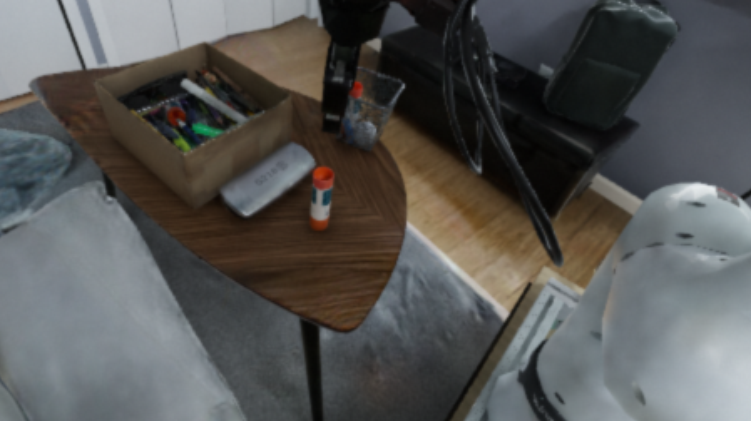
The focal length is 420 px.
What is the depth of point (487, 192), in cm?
203.9
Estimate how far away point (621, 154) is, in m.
1.956
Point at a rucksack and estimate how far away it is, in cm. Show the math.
Pixel: (591, 62)
Edge pixels: (575, 36), (645, 83)
Span in the image = sqrt((645 - 575)^2 + (83 - 36)^2) = 84 px
Real span ≈ 31.5 cm
Depth = focal length * real span / span in the image = 420 * 31.5 / 84 = 157.5 cm
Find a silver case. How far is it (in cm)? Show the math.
Pixel: (278, 176)
Edge pixels: (255, 162), (279, 198)
Span in the image = sqrt((279 - 255)^2 + (198 - 162)^2) = 43 px
Real span ≈ 6.7 cm
Depth = focal length * real span / span in the image = 420 * 6.7 / 43 = 65.4 cm
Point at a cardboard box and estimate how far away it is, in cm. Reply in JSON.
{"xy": [166, 161], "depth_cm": 58.0}
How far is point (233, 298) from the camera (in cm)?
101.1
